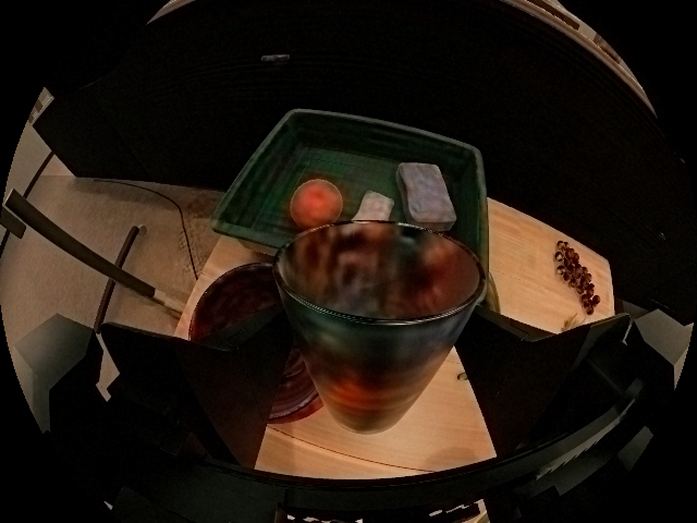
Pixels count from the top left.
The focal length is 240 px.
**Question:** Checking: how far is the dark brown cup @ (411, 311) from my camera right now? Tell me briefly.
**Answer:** The camera is 124 millimeters from the dark brown cup @ (411, 311).

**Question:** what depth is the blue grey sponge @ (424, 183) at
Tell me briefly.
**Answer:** Roughly 336 millimeters from the viewpoint.

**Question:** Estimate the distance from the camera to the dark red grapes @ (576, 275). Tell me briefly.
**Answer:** Close to 286 millimeters.

